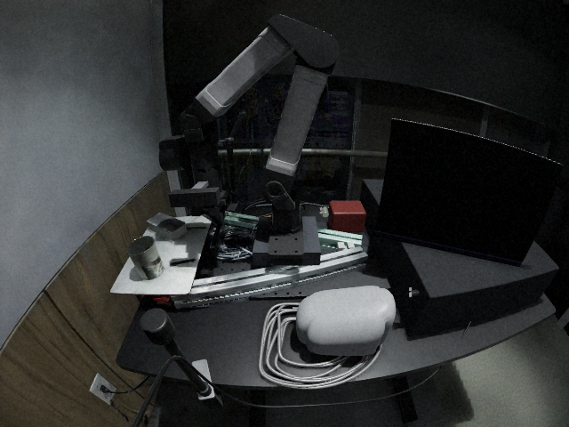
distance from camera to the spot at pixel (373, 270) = 54.8 cm
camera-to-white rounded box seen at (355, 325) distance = 32.7 cm
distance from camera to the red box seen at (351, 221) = 66.1 cm
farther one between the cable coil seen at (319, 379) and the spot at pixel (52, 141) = the spot at pixel (52, 141)
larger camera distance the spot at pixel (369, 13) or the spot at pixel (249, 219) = the spot at pixel (369, 13)
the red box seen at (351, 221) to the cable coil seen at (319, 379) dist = 42.8 cm
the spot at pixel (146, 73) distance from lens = 92.5 cm
